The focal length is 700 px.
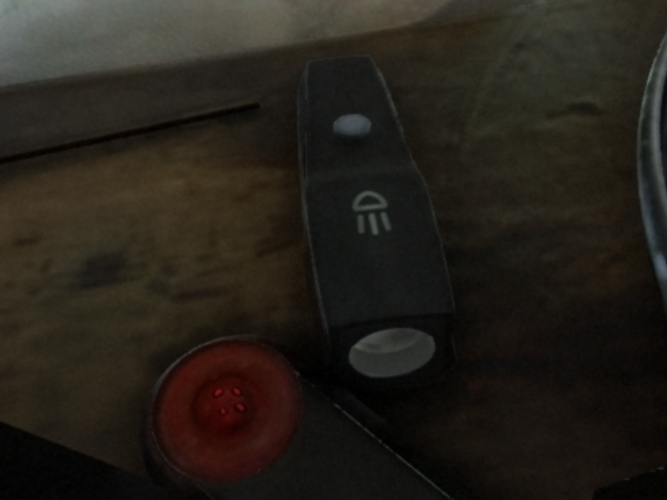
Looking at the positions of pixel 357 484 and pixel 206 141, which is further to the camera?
pixel 206 141

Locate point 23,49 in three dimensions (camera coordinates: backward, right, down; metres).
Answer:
(-0.251, -0.112, -0.073)

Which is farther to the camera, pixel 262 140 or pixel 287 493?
pixel 262 140

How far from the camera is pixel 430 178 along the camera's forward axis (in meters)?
0.213

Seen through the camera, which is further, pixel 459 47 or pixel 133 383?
pixel 459 47

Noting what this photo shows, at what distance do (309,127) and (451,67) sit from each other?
3.19 inches

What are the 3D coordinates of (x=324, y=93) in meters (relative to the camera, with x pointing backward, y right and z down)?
(-0.196, -0.002, -0.044)

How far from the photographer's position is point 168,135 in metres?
0.230

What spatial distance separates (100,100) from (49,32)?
33 mm

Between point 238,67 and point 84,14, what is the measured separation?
0.188 ft

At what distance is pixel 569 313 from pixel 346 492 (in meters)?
0.081

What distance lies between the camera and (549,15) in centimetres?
25.8

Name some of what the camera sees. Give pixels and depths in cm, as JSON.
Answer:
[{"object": "black torch", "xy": [369, 204], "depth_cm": 15.9}]

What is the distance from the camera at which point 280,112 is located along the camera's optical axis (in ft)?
0.766

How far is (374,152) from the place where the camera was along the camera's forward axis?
0.175 meters

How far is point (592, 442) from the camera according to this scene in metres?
0.164

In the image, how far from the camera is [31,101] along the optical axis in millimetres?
243

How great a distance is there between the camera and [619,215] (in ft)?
0.660
